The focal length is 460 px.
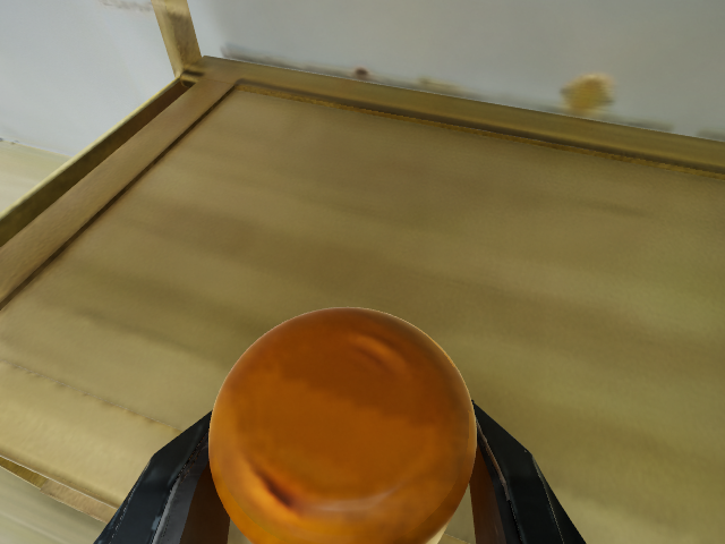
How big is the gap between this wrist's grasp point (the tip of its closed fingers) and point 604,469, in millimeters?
74

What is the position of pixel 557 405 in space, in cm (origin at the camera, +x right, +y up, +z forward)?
(5.9, -4.0, 13.6)

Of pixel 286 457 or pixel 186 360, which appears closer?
pixel 286 457

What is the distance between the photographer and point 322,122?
23.6 centimetres

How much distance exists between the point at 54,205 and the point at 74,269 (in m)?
0.040

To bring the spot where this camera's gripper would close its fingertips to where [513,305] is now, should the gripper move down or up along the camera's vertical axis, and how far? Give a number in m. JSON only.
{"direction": "up", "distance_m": 0.021}

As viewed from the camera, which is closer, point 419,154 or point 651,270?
point 651,270

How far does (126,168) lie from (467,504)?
0.196 metres

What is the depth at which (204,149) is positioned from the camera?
8.76 inches

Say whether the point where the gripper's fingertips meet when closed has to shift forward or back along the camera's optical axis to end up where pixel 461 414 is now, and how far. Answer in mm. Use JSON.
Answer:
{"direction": "back", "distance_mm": 25}

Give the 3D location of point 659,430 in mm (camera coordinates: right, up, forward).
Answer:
(86, -46, 131)

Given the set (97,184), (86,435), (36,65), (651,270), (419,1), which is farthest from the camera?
(36,65)

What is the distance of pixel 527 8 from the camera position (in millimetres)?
213

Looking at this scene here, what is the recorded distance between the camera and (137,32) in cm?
32.2

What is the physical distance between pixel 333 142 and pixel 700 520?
19.5cm

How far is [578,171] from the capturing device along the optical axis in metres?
0.207

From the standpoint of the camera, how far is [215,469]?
0.262 feet

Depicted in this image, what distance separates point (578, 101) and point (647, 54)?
0.037 m

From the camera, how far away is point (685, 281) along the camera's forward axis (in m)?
0.166

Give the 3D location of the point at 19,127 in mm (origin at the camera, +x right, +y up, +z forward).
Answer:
(-354, 149, 471)

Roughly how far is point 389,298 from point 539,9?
158 mm

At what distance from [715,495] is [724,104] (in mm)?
201

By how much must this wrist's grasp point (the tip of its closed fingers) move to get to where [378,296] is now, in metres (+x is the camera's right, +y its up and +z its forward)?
(0.010, 0.024, 0.054)

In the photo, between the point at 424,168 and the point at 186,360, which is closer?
the point at 186,360

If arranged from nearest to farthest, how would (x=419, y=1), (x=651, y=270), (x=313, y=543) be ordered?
(x=313, y=543) < (x=651, y=270) < (x=419, y=1)

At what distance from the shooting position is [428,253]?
176 millimetres

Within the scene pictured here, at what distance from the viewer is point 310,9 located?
26.0cm
